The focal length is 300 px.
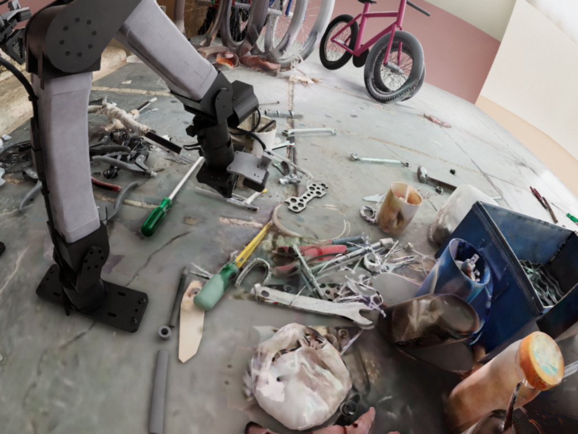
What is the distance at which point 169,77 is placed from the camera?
32.5 cm

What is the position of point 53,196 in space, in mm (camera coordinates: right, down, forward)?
(-261, -22, 255)

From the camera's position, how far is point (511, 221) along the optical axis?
587 mm

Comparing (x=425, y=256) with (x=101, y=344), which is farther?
(x=425, y=256)

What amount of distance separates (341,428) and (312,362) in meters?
0.10

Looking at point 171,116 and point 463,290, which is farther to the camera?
point 171,116

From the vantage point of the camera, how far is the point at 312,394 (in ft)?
1.11

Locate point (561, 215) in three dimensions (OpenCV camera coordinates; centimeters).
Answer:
(165.9, -1.2, 125.1)

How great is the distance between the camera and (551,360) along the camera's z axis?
25.4 centimetres

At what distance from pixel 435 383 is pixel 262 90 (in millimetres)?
1334

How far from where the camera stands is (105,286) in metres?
0.39

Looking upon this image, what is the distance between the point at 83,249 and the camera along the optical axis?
0.30m

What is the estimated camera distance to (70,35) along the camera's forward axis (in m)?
0.16

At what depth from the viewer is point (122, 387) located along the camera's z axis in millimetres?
308

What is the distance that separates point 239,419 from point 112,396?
17.5cm

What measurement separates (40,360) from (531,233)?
109.2 cm

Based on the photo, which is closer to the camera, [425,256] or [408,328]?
[408,328]
